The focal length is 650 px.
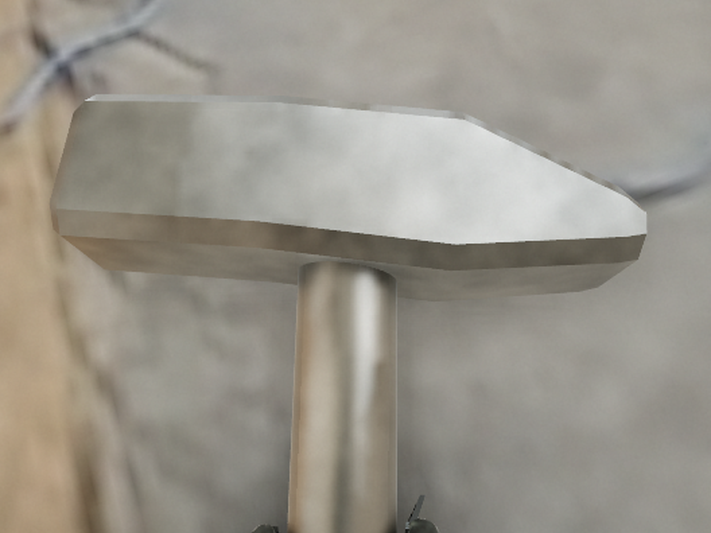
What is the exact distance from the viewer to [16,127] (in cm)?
16.3

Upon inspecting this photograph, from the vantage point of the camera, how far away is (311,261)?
0.097 metres

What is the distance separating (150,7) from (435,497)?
0.144 meters

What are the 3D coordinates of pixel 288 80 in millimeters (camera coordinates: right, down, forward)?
(-17, -47, 164)

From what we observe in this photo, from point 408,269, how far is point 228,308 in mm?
60

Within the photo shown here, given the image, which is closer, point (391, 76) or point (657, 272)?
point (657, 272)

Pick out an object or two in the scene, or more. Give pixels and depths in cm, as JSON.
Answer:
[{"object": "silver hammer", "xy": [473, 234], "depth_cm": 9.1}]

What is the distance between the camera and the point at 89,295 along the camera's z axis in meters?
0.145

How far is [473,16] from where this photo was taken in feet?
0.555

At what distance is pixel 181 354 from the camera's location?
139mm

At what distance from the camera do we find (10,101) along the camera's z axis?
0.166 meters

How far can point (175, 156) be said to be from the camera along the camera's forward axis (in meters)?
0.095

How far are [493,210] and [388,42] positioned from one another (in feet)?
0.297

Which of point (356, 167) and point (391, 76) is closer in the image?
point (356, 167)

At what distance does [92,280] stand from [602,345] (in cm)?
11.2

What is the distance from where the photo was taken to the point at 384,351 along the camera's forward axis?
9.4 centimetres

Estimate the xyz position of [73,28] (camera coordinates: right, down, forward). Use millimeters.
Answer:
(-76, -64, 174)

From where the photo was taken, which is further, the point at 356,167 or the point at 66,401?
the point at 66,401
